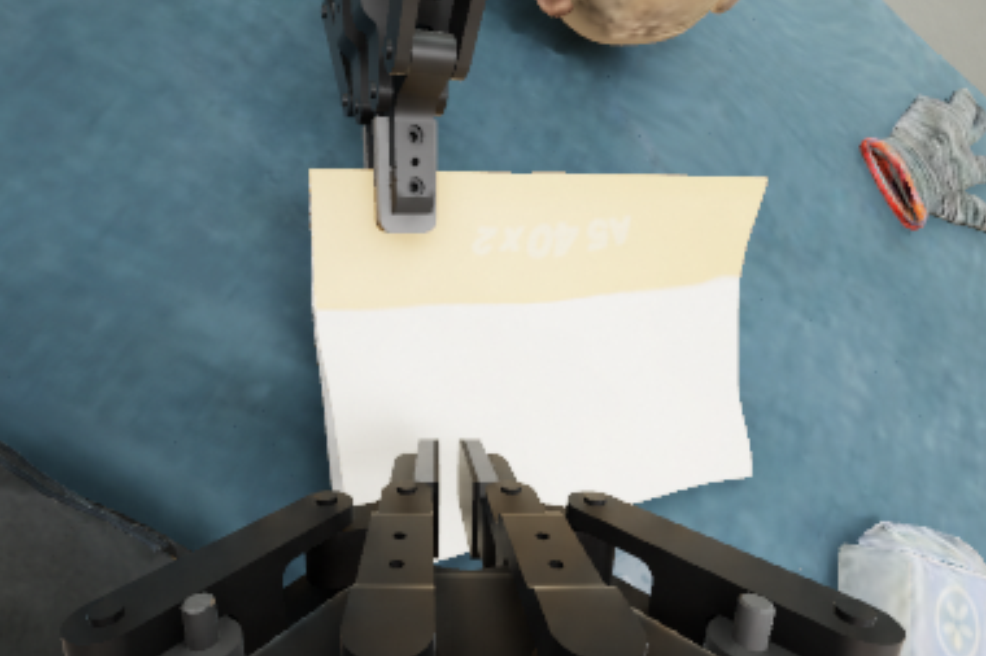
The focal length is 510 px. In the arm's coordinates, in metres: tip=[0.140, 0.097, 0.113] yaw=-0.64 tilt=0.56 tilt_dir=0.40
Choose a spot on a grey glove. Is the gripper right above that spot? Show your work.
Grey glove: at (909, 180)
Where the gripper would land: (412, 482)
Gap right in the picture ≈ 0.373 m
Gap up in the picture ≈ 0.223 m
Picture right, in the arm's axes = (cos(yaw), sin(yaw)) = (cos(-0.64), sin(-0.64)) = (0.802, -0.597)
Picture up, in the arm's axes = (-sin(yaw), cos(yaw)) = (0.597, 0.802)
Move = gap right × picture right + gap up × picture up = 0.373 × (0.802, -0.597) + 0.223 × (0.597, 0.802) = (0.432, -0.044) m
Goal = tip + move = (0.140, 0.097) + (0.432, -0.044) = (0.572, 0.053) m
Distance to move = √(0.432² + (-0.044)²) = 0.434 m
Lined up (within 0.02 m)? 0.434 ≥ 0.02, so no
